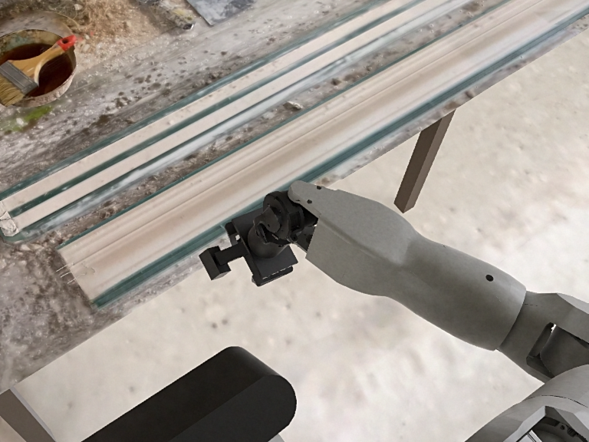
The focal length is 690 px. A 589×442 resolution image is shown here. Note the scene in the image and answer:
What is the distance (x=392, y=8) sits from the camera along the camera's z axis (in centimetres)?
168.7

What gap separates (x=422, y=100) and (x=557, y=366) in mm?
816

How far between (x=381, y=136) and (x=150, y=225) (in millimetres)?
528

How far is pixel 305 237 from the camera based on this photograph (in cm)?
96.5

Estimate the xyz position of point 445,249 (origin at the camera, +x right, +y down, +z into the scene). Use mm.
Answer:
(195, 36, 890)

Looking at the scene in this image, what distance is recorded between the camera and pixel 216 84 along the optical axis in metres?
1.517

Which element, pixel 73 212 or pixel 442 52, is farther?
pixel 442 52

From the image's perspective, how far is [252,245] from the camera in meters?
1.022

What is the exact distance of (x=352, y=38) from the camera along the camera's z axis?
1.625 metres

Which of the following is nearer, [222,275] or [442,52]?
[222,275]

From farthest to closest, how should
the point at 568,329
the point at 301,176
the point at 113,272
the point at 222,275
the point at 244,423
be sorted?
the point at 301,176 > the point at 113,272 > the point at 222,275 > the point at 568,329 > the point at 244,423

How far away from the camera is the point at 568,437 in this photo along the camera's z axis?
576 millimetres

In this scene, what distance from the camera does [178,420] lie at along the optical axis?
0.309m

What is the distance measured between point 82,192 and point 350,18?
767 millimetres

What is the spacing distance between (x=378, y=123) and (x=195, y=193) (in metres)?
0.426

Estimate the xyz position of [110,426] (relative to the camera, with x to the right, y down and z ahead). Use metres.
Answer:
(-0.087, 0.097, 0.325)

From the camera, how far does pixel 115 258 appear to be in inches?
50.22
